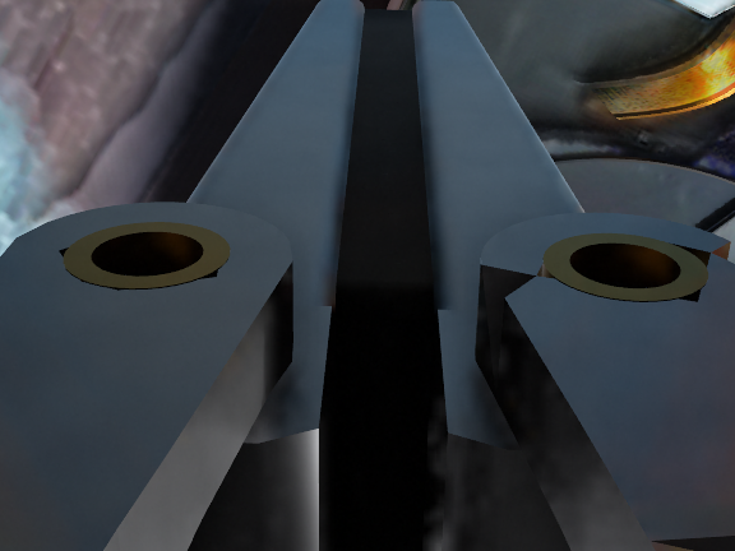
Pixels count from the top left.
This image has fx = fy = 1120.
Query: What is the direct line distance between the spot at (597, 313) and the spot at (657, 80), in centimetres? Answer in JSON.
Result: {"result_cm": 11.7}
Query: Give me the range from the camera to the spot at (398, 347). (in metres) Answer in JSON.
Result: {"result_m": 0.053}
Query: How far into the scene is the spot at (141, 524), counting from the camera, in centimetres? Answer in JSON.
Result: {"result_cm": 2.8}
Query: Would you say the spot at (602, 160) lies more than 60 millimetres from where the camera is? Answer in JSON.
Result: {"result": true}
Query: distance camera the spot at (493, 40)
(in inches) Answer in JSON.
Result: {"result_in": 5.8}
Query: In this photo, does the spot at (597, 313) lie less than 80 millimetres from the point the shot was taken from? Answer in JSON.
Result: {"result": true}
